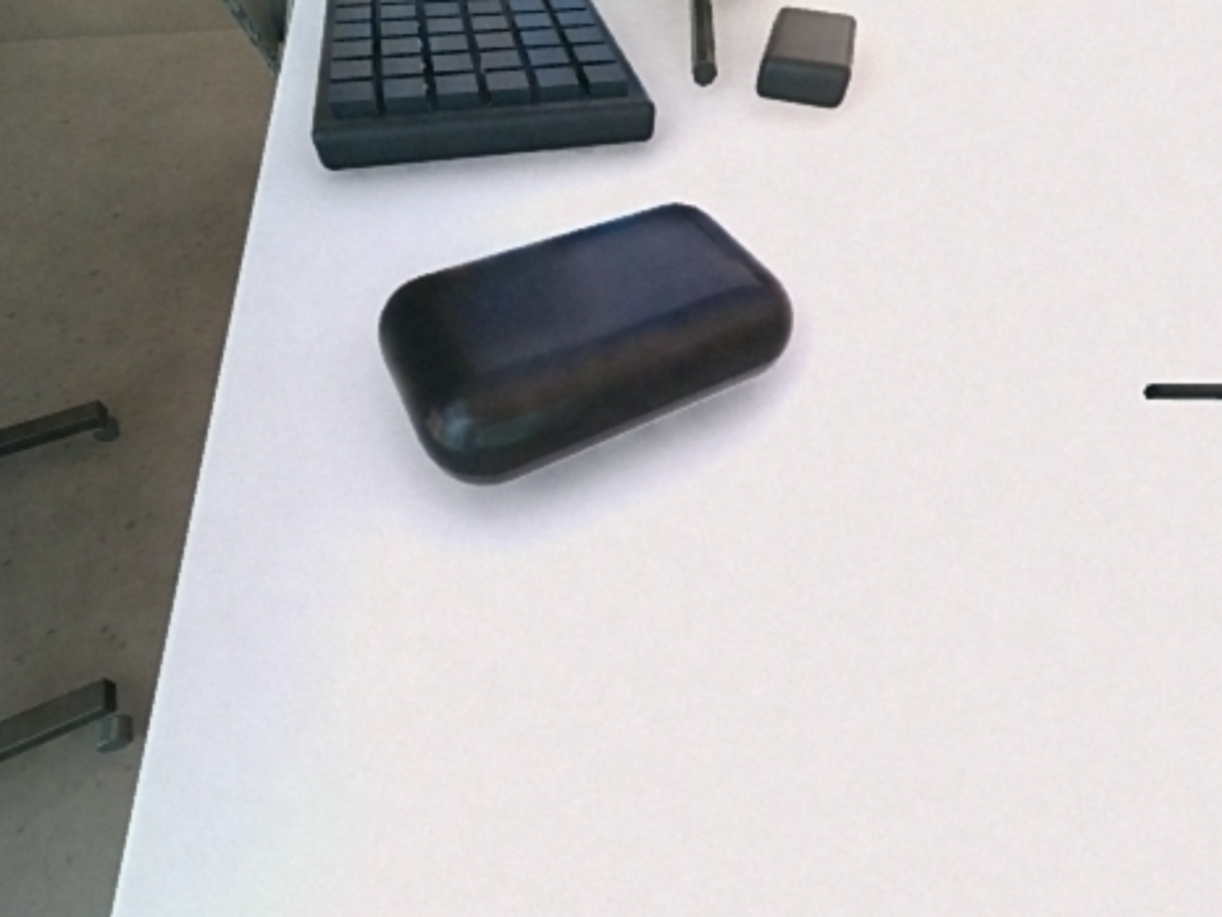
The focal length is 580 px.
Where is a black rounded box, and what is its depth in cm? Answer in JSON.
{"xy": [474, 353], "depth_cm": 12.1}
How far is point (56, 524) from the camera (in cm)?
97.1
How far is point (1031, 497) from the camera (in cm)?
14.3
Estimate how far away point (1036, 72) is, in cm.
29.3
